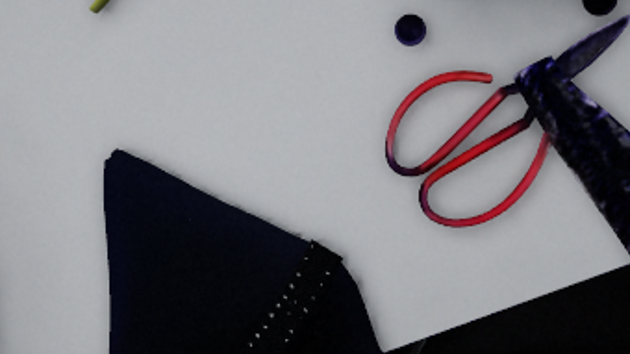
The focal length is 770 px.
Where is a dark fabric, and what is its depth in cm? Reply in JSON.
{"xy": [260, 328], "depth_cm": 50.0}
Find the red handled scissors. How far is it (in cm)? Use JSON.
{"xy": [436, 175], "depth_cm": 49.8}
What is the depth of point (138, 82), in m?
0.521
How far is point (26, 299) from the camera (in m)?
0.522
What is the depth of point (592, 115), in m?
0.490
